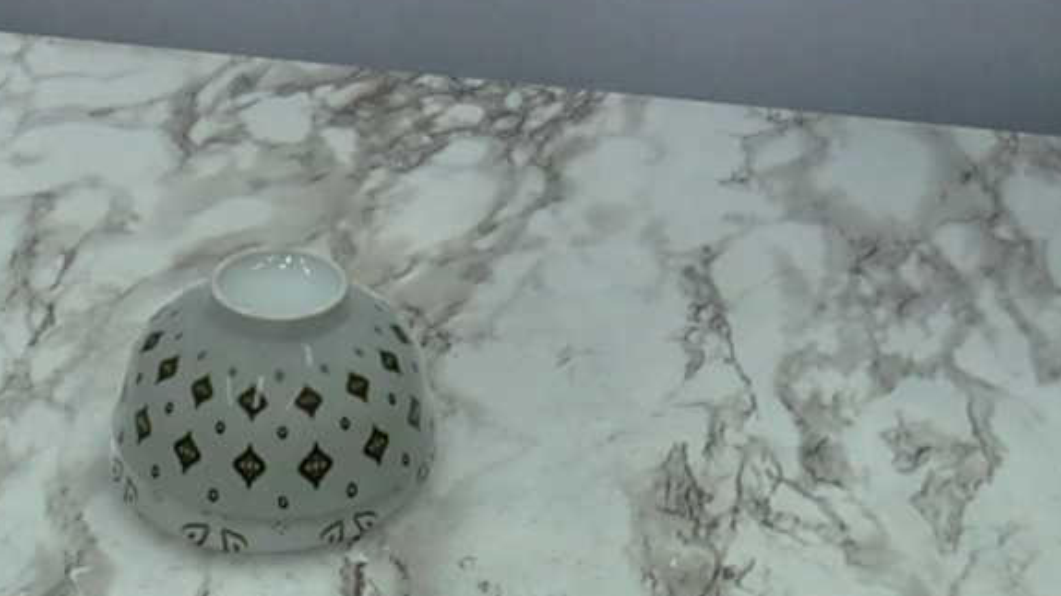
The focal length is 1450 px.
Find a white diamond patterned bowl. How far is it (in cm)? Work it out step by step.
Position in the image: (318, 373)
Endpoints: (151, 486), (397, 311)
Size in pixels = √((397 - 151)² + (486 - 311)²) = 302 px
Actual size ≈ 10.5 cm
Distance = focal length × actual size / size in pixels = 1450 × 10.5 / 302 = 50.4 cm
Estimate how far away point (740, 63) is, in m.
0.84
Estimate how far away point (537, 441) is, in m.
0.54
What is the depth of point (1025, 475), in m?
0.53
